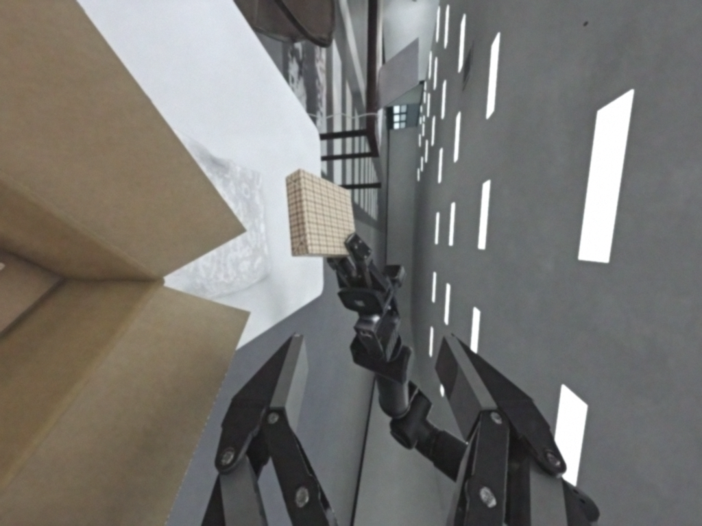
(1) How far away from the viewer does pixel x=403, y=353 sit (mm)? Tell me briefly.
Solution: Pixel x=403, y=353 lies at roughly 431 mm from the camera.
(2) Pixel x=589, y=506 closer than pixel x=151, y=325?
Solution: no
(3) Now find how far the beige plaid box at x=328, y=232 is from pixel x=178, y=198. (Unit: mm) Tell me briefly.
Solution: The estimated distance from the beige plaid box at x=328, y=232 to pixel x=178, y=198 is 165 mm.
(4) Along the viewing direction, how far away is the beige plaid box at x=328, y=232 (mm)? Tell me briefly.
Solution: In this image, the depth of the beige plaid box at x=328, y=232 is roughly 275 mm.
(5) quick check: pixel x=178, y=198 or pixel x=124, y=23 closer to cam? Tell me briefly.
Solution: Of pixel x=178, y=198 and pixel x=124, y=23, the shallower in depth is pixel x=178, y=198.
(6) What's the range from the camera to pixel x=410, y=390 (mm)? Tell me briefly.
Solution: Pixel x=410, y=390 has a depth from the camera of 583 mm.
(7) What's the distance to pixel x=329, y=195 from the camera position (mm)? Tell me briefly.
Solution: Pixel x=329, y=195 is at a depth of 286 mm.
